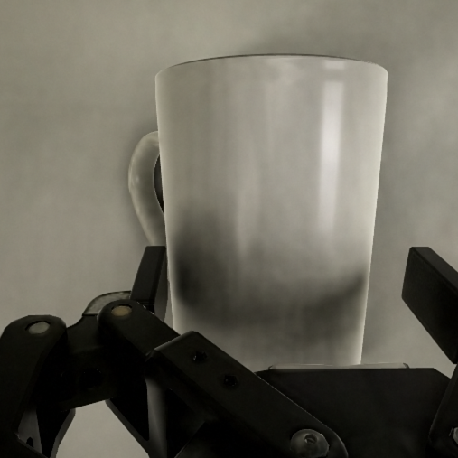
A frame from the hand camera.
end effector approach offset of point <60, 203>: 7cm
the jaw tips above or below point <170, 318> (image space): above
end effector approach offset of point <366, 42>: 5cm
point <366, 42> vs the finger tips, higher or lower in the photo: higher
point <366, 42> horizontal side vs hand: right
